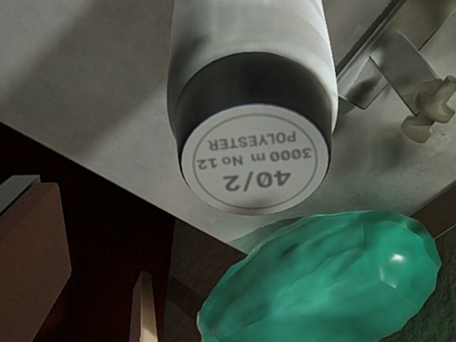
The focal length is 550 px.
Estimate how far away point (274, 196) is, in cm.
11.8
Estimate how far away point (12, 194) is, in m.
0.07
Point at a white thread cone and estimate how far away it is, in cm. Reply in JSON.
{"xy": [254, 66], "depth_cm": 10.8}
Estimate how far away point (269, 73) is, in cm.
10.7
